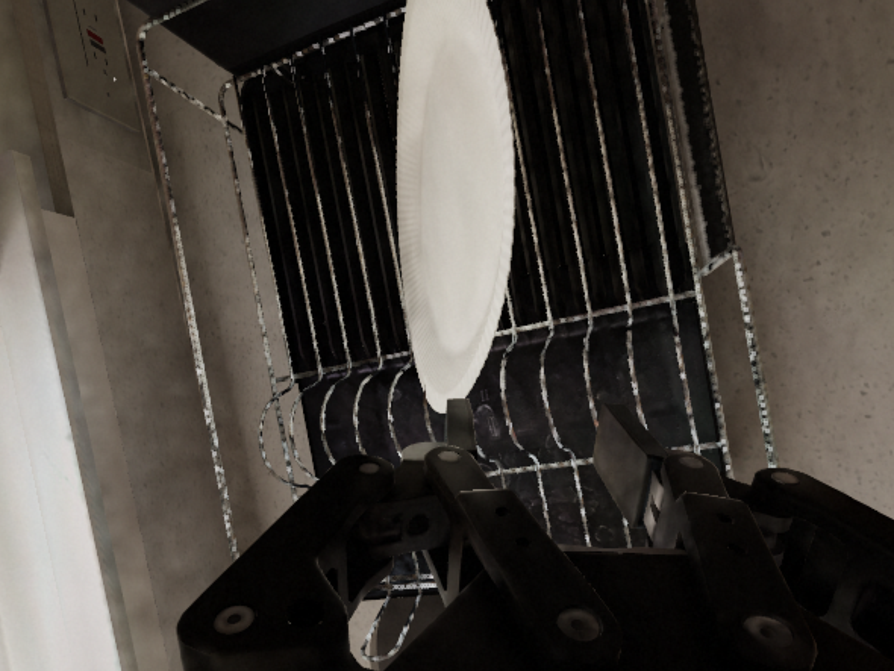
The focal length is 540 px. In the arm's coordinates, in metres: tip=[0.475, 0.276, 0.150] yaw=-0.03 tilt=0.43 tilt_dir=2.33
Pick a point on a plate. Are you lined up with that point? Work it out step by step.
Plate: pixel (437, 117)
Spot straight below the gripper: (564, 391)
Offset right in the image ~ -0.074 m
Offset up in the image ~ 0.156 m
Image right, in the arm's axes = (cos(yaw), sin(yaw)) = (cos(-0.03), sin(-0.03)) = (1.000, -0.030)
Image up, in the arm's axes = (-sin(yaw), cos(yaw)) = (0.030, 1.000)
Move = offset right * image right + offset up * image up = -0.074 * (1.000, -0.030) + 0.156 * (0.030, 1.000) = (-0.069, 0.158) m
Goal = tip + move = (0.475, 0.276) + (-0.069, 0.158) = (0.406, 0.434) m
Length of the move = sqrt((-0.069)**2 + 0.158**2) = 0.172 m
Lined up (within 0.02 m)? 0.172 >= 0.02, so no
